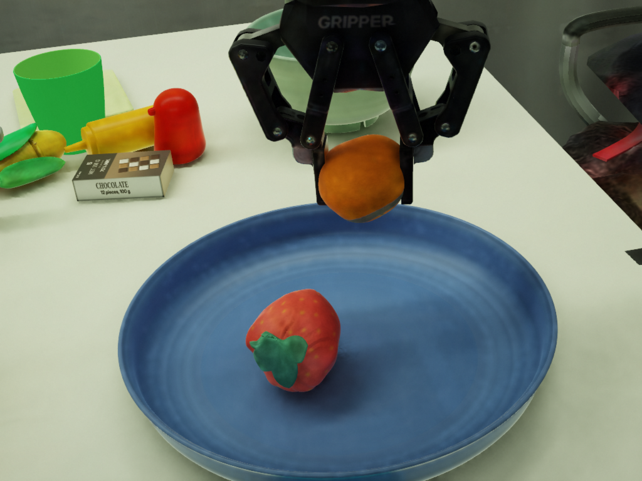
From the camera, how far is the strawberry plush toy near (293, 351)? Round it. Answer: 44 cm.
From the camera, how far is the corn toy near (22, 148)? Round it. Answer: 71 cm.
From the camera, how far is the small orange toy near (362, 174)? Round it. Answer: 46 cm.
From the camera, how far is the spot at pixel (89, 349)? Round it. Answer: 53 cm.
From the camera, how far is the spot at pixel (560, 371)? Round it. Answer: 48 cm.
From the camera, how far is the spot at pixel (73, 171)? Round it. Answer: 74 cm.
